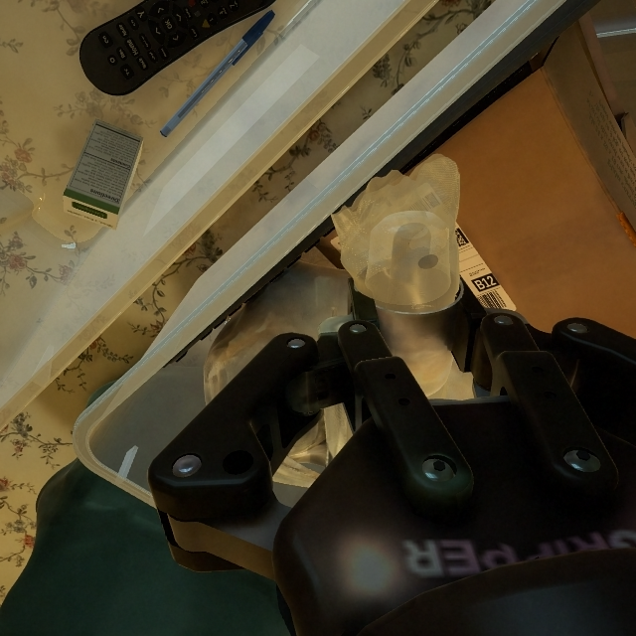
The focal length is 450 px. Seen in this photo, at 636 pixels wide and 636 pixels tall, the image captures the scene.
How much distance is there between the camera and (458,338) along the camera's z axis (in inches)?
5.90

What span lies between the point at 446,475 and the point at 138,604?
34.8 centimetres

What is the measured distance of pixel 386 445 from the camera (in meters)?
0.088

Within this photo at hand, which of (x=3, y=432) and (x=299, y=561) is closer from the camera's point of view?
(x=299, y=561)

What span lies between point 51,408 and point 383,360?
614 millimetres

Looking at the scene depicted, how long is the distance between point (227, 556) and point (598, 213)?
0.359 meters

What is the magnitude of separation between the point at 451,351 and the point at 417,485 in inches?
3.60

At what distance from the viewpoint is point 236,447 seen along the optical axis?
8.9 cm

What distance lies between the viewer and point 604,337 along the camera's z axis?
0.387 feet

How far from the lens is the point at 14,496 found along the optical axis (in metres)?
0.613

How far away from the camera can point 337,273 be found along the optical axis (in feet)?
1.253

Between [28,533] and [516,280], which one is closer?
[516,280]

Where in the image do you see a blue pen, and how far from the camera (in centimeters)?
(203, 89), 41.9 centimeters

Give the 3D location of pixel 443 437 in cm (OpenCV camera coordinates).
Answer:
(2.3, 2.2, 8.3)

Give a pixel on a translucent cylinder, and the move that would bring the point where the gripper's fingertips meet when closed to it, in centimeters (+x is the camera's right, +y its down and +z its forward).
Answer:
(416, 266), offset (-0.1, -0.8, -3.5)

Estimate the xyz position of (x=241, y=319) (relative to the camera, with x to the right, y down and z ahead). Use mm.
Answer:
(-68, 1, 396)

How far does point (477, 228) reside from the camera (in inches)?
14.53

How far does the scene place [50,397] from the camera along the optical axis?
581 mm

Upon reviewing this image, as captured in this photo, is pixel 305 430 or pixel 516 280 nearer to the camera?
pixel 305 430

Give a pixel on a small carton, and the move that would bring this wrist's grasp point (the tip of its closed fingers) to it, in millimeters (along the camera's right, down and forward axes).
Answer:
(88, 179), offset (-231, -112, 213)
